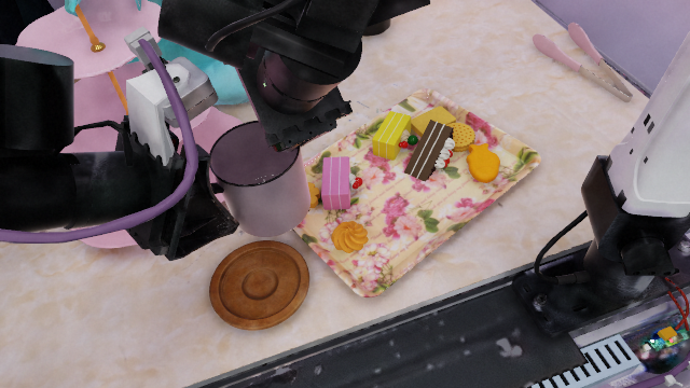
(1) Straight-line distance, the point at (376,11) to the dark chocolate cake slice @ (424,166)?
Solution: 0.38 meters
(2) Say how far the orange toy food @ (478,160) is from the point at (188,102).
Solution: 0.39 meters
(3) Check whether the distance from the camera to the dark chocolate cake slice @ (424,166) is below 0.29 meters. (yes/no)
Solution: no
(4) Find the real distance, not the image one, between the yellow cake block @ (384,138) and the brown plate @ (273,276).
Solution: 0.23 meters
